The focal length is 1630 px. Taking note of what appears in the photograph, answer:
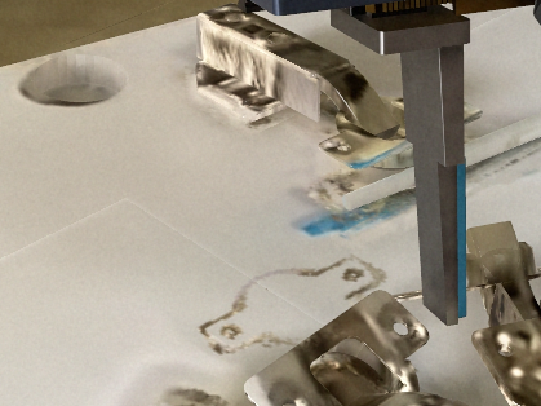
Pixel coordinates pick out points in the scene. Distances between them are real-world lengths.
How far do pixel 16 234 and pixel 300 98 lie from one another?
0.120m

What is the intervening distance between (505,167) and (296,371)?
16.4cm

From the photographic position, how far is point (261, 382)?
0.444 meters

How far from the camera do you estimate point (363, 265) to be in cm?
52.9

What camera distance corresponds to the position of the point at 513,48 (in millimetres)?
656

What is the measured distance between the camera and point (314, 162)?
0.579 metres

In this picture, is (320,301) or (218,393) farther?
(320,301)

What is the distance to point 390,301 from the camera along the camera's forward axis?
47.8 cm

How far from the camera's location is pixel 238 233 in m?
0.541

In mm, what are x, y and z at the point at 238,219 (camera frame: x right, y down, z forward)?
(-11, 5, 548)

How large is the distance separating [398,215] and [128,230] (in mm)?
91

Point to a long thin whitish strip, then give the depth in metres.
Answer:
(523, 133), 0.586 metres

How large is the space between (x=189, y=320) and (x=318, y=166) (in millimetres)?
99

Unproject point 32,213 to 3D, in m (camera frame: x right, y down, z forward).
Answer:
(-0.079, 0.004, 0.545)

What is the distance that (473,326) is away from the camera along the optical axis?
50.5cm

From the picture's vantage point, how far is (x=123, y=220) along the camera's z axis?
544 mm

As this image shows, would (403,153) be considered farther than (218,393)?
Yes

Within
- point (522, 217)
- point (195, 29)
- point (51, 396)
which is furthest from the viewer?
point (195, 29)
